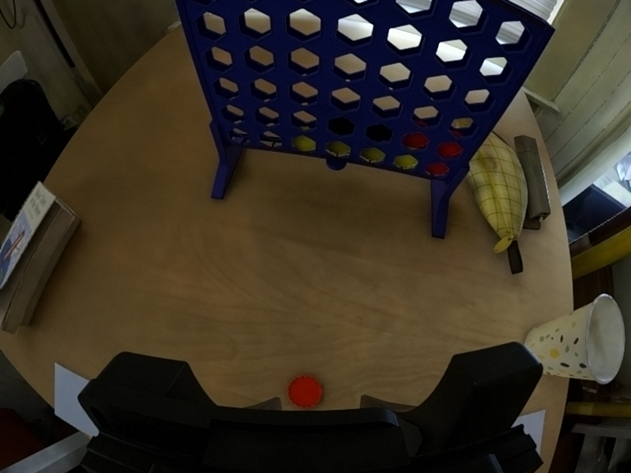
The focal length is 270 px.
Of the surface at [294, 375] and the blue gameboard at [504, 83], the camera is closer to the blue gameboard at [504, 83].
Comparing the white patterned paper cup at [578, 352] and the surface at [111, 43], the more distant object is the surface at [111, 43].
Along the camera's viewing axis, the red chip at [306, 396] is 8.9 in out.
